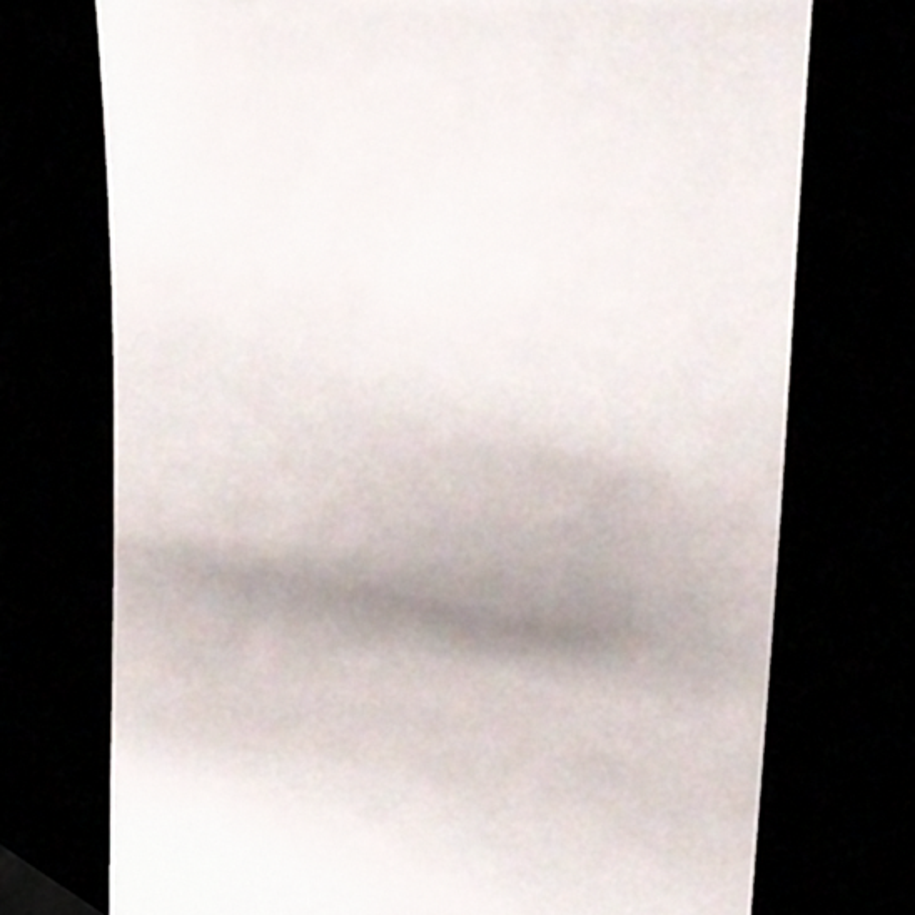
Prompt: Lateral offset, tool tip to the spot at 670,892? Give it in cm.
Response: 2.6 cm right

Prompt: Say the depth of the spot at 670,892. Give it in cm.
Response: 15.2 cm

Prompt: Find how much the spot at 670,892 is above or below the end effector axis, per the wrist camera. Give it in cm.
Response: 2.9 cm down

